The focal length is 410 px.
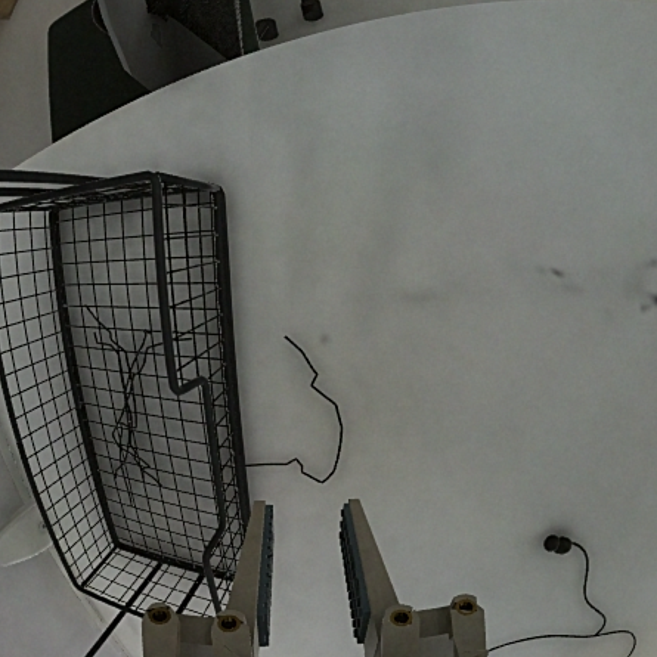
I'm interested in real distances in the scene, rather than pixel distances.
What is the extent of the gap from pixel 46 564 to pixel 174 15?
0.52 meters

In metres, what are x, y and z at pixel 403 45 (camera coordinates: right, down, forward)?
(0.037, -0.126, 0.150)

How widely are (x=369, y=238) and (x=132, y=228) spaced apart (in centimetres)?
12.4

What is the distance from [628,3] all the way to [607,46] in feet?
0.12

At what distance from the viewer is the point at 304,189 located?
175mm

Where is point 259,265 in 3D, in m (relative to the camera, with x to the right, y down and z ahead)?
(-0.032, -0.030, 0.187)

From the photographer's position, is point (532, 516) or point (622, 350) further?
point (532, 516)

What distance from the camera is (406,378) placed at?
0.615 feet

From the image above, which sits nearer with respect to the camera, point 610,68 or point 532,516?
point 610,68

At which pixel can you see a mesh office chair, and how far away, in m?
[148, 49], 0.222 m

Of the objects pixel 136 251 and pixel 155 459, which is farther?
pixel 155 459

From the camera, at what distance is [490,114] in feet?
0.50

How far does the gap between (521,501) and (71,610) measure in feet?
1.31

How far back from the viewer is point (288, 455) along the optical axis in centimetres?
20.9

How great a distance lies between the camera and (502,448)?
0.615ft

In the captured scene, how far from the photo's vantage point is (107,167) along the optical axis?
18.8 centimetres

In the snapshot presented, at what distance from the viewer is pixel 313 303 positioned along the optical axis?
18.7 cm

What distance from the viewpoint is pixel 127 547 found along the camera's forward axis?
0.25m
